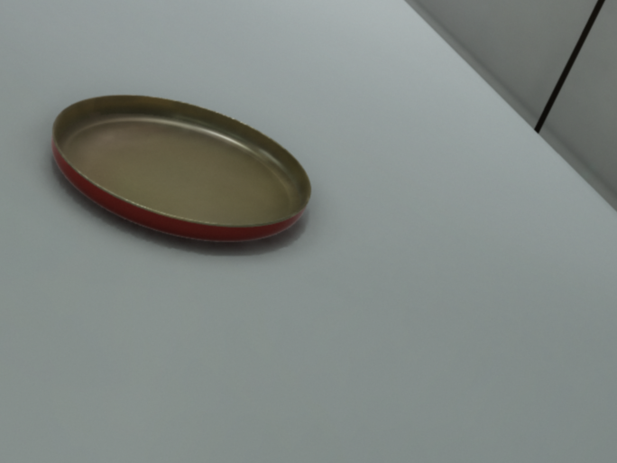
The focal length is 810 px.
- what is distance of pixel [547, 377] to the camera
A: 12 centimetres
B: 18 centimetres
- B: 18 centimetres
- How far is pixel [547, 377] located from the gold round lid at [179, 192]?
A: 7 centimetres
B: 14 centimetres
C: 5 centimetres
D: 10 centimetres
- D: 10 centimetres
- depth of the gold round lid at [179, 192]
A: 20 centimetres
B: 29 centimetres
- A: 20 centimetres
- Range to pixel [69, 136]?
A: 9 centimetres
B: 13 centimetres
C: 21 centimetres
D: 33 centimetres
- C: 21 centimetres
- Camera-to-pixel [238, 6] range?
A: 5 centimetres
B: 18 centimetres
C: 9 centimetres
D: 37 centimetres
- D: 37 centimetres
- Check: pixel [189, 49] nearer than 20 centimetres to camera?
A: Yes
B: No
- B: No
